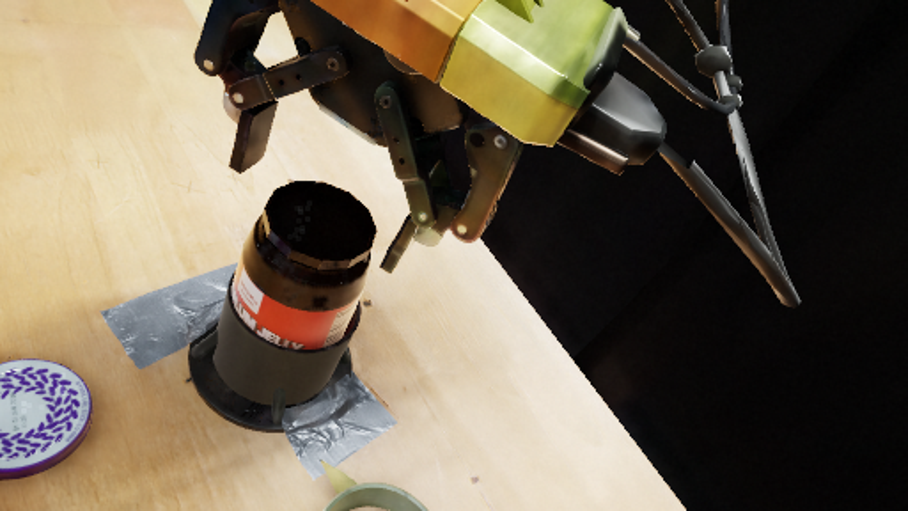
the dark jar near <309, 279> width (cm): 7
